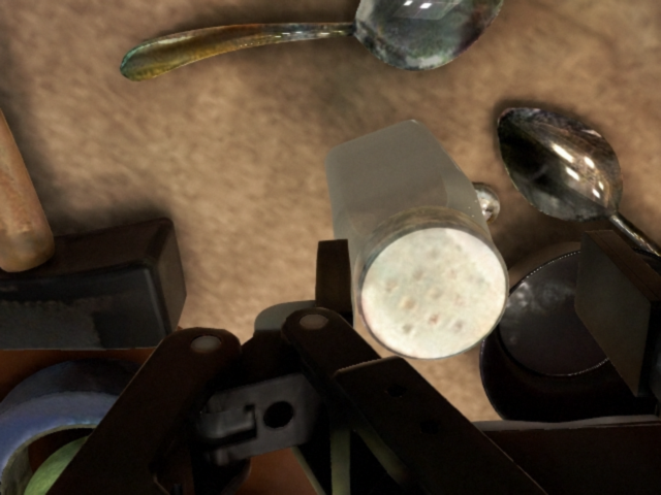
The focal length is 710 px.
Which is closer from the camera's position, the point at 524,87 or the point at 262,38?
the point at 262,38

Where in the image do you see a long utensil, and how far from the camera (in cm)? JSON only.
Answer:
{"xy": [436, 39], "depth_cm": 25.9}

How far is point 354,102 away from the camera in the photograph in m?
0.273

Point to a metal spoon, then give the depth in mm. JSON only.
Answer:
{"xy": [561, 165], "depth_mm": 282}

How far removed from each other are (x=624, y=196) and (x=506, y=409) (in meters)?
0.100

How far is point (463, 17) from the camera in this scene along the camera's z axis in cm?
25.7

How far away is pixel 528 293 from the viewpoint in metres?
0.300

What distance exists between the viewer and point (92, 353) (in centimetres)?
31.4

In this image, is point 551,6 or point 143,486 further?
point 551,6

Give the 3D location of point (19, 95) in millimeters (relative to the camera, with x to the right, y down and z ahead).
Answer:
(-118, -58, 269)

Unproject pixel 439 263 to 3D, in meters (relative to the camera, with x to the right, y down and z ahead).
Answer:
(0.028, 0.004, 0.184)

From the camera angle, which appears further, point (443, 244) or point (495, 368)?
point (495, 368)

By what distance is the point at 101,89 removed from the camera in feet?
0.881

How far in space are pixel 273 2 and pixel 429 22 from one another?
57mm

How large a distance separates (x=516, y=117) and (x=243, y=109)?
0.105m

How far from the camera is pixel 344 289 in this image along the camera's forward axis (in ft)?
0.466

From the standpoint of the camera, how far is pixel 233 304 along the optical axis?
30.4 centimetres

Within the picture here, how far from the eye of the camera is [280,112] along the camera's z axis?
0.273 meters

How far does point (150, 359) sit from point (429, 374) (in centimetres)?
22.3
